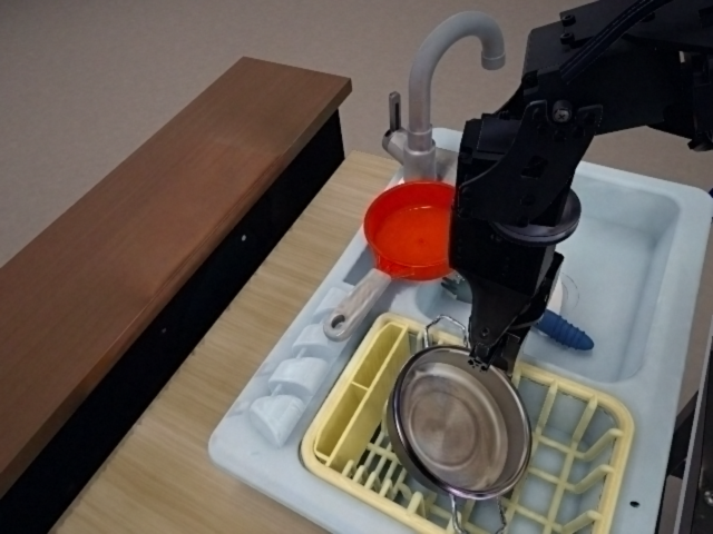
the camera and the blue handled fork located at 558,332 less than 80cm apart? Yes.
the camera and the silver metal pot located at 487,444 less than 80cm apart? Yes.
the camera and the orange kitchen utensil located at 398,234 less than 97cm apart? Yes.
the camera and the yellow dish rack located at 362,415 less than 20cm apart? No.
